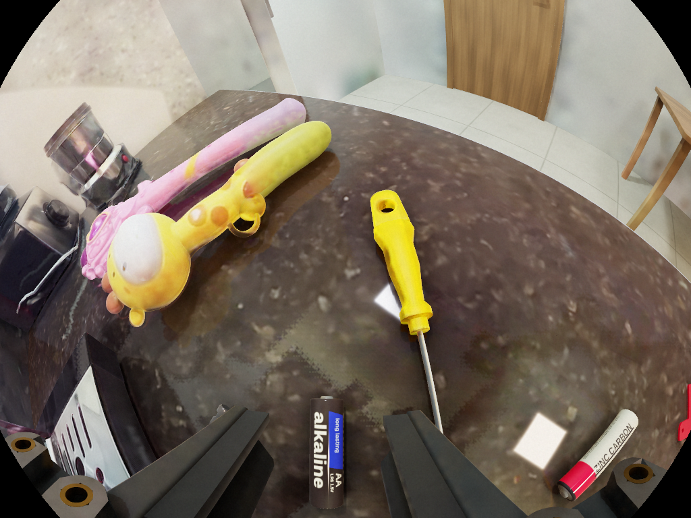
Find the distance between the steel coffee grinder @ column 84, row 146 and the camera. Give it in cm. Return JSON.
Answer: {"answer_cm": 21.6}
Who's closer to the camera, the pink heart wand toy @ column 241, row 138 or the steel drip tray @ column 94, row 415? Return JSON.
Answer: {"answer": "steel drip tray"}
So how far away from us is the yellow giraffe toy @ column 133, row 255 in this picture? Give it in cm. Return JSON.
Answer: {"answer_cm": 11.7}
